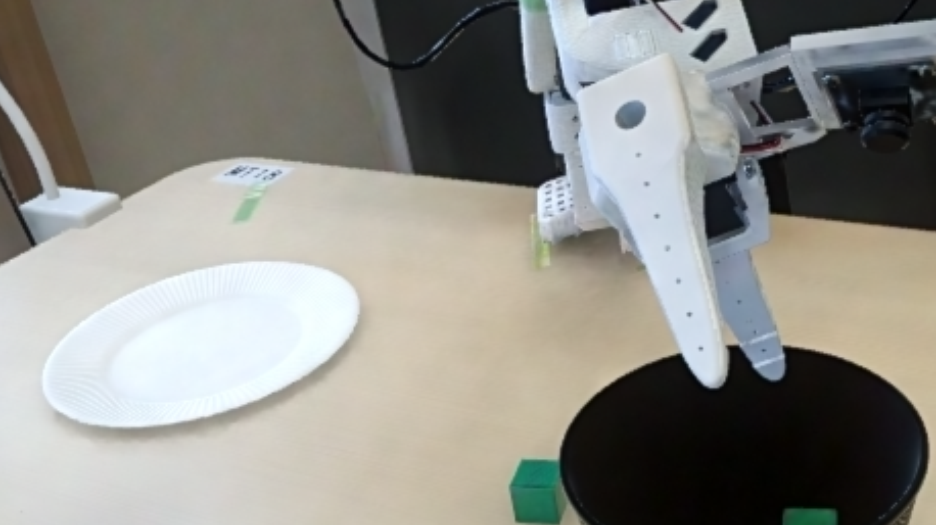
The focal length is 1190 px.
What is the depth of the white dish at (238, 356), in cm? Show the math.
Real size ≈ 17.9 cm
Edges: (43, 388), (357, 299)
Size in pixels = √((357 - 43)² + (388 - 299)²) = 326 px
Depth = focal length · real size / size in pixels = 1190 · 17.9 / 326 = 65.3 cm
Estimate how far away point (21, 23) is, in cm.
159.5
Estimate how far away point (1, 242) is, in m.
1.713
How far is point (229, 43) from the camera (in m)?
2.052
